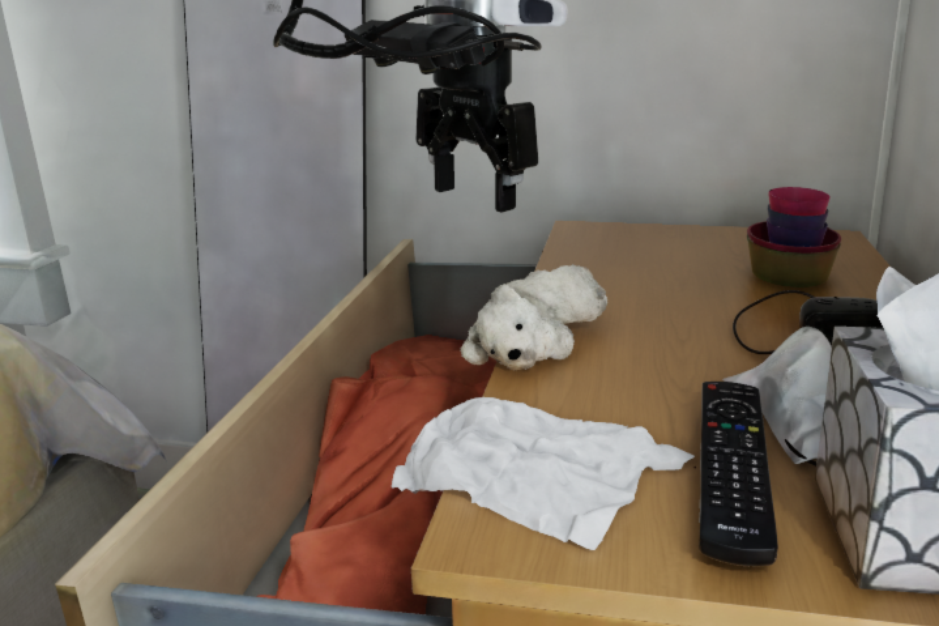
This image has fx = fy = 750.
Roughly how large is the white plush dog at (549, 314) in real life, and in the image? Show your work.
True span ≈ 16.4 cm
Opposite edges: (467, 337), (607, 299)
Span in pixels = sqrt((607 - 467)^2 + (337 - 299)^2) = 145 px
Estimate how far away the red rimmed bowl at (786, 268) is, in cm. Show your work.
True span ≈ 9.9 cm
Opposite edges: (751, 258), (831, 266)
Span in pixels = sqrt((831 - 751)^2 + (266 - 258)^2) = 80 px
Distance from the camera = focal length * true span / span in pixels = 750 * 9.9 / 80 = 92.8 cm
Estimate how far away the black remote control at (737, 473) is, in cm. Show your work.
True span ≈ 5.1 cm
Opposite edges: (700, 473), (769, 473)
Span in pixels = 769 - 700 = 69 px
Distance from the camera = focal length * true span / span in pixels = 750 * 5.1 / 69 = 55.4 cm
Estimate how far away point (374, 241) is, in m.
1.436
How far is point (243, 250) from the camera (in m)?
1.417
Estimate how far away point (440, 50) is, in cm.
54.0
